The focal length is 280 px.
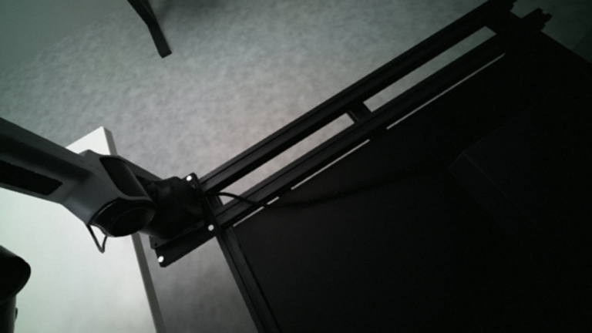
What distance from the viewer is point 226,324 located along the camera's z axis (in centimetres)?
111.2

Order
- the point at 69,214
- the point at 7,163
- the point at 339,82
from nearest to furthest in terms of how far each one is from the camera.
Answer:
1. the point at 7,163
2. the point at 69,214
3. the point at 339,82

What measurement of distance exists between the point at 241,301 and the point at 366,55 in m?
1.345

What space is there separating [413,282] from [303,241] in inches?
6.89

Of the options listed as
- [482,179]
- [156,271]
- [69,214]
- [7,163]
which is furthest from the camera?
[156,271]

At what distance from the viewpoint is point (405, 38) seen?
148.8 centimetres

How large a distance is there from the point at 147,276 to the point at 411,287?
1.424 feet

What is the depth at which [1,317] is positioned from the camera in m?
0.305

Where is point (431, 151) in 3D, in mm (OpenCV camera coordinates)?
(233, -26, 478)

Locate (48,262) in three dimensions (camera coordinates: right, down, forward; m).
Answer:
(-0.455, 0.177, 0.510)

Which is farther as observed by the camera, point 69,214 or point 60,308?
point 69,214

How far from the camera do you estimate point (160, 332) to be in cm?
43.9

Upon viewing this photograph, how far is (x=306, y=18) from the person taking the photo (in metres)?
1.679

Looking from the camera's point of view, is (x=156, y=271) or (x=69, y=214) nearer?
(x=69, y=214)

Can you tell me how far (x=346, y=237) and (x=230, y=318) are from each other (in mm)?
902

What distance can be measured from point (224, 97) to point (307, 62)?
0.503 m

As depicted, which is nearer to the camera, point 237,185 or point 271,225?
point 271,225

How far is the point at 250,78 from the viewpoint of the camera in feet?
5.178

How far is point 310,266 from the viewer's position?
17.41 inches

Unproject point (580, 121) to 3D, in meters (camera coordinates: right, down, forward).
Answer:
(0.396, -0.063, 0.385)

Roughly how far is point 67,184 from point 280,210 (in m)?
0.296

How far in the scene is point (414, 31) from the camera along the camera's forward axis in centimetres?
149.5

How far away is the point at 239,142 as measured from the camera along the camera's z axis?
142.6cm
